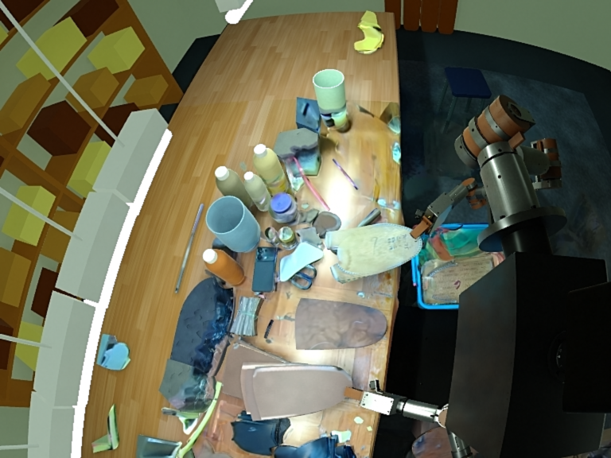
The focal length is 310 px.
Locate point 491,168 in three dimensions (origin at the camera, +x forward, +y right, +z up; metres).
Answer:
(0.484, 0.334, 0.110)

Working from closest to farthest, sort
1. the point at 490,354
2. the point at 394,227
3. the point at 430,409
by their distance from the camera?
the point at 490,354, the point at 430,409, the point at 394,227

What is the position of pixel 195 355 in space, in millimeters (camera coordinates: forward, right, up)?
(909, -358, -412)

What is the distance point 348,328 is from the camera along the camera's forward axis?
3.032 feet

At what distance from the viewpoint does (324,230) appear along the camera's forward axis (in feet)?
3.408

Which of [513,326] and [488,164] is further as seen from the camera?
[488,164]

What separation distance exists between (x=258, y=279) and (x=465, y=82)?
177.2cm

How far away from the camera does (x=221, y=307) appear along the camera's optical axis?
3.160ft

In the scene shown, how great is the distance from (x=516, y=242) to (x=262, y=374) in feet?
2.489

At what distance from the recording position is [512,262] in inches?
14.06

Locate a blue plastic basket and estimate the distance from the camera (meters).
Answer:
[440,307], 0.997 meters

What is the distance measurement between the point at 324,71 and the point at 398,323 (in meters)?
1.069

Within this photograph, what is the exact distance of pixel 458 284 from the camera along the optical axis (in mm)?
1065

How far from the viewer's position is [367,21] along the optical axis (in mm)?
1541

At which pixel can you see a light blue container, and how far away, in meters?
[228, 224], 1.067 meters

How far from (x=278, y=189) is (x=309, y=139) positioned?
25.8 centimetres

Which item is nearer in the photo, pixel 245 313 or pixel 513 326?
pixel 513 326

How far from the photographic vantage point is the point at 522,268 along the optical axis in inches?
13.52

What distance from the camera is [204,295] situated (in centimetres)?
98.8
